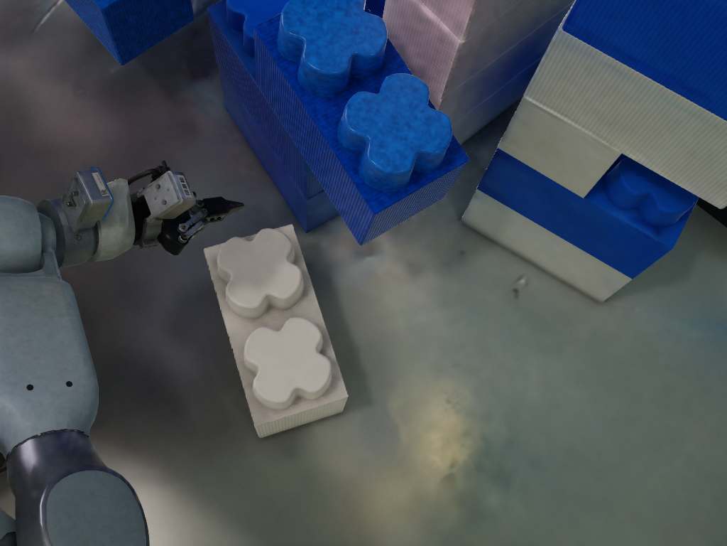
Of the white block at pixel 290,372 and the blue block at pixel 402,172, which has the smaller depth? The blue block.
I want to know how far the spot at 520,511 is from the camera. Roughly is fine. 1.4 m.
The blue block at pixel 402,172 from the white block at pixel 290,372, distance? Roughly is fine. 0.4 m.
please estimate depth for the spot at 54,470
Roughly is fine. 0.6 m.
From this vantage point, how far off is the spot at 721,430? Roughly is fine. 1.4 m.
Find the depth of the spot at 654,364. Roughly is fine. 1.5 m.
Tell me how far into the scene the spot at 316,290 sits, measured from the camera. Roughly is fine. 1.5 m.
